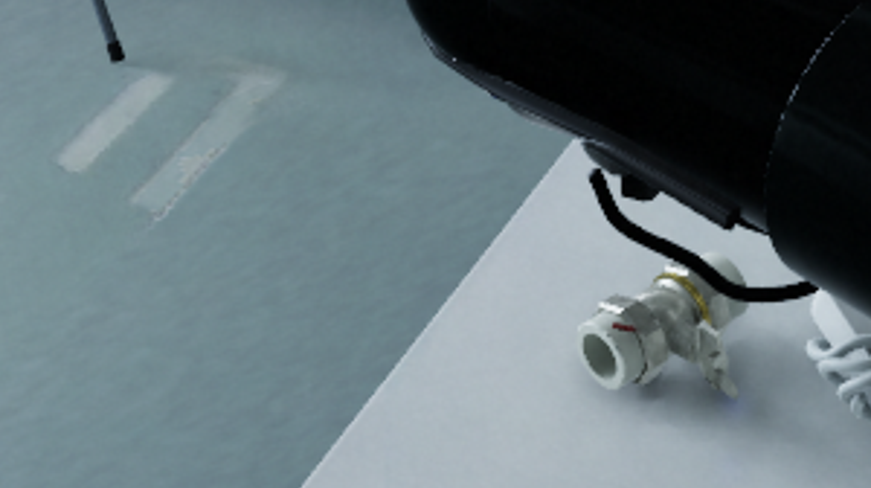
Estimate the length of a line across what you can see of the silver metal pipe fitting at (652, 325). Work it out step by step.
Actual size ≈ 6.9 cm
Opposite edges: (586, 320), (722, 332)
Size in pixels = √((722 − 586)² + (332 − 320)²) = 137 px
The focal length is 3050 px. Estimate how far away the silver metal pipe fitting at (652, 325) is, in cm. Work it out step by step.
Distance = focal length × actual size / size in pixels = 3050 × 6.9 / 137 = 153.6 cm
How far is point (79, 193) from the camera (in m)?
2.945
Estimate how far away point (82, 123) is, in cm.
304.0
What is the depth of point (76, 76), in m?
3.108
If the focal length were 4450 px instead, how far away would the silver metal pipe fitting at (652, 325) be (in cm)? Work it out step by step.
Distance = focal length × actual size / size in pixels = 4450 × 6.9 / 137 = 224.1 cm
